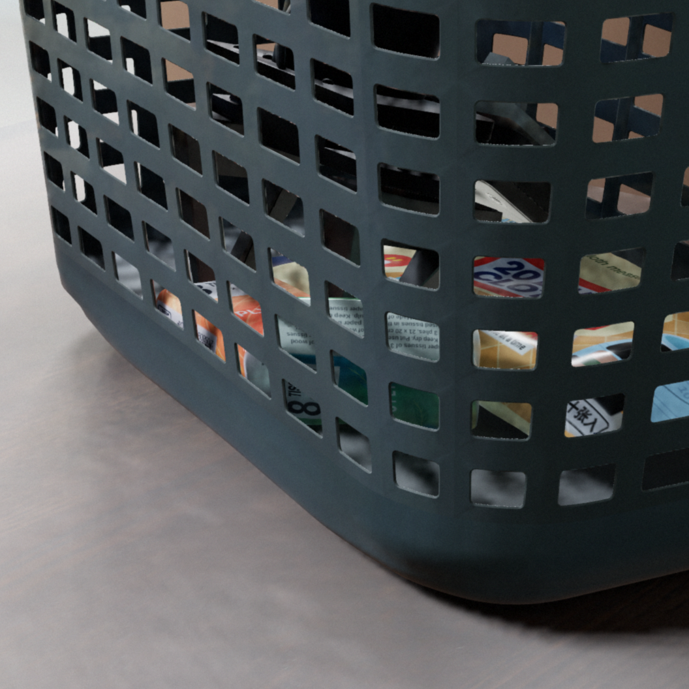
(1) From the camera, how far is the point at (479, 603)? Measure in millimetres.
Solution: about 665 mm
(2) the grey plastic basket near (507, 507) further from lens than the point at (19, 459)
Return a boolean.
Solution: false
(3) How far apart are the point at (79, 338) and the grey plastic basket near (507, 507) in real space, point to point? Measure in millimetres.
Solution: about 313 mm
